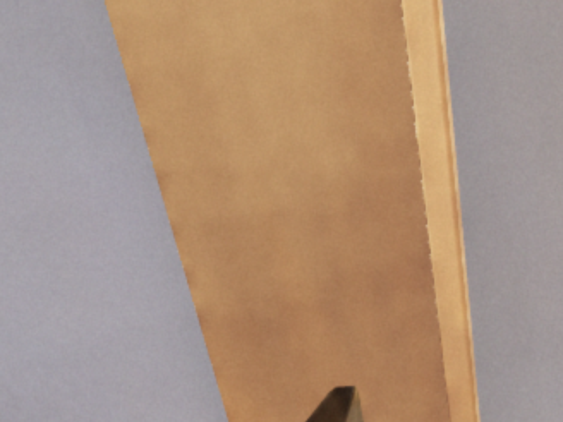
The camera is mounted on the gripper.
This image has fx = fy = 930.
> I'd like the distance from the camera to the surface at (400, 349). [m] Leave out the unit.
0.166
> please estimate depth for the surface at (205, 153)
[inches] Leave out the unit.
5.9
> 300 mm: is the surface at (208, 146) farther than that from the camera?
no
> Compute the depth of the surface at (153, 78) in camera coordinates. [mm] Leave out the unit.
144
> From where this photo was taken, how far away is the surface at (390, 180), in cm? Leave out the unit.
14.8
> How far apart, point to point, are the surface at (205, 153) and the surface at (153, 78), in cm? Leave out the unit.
1.4
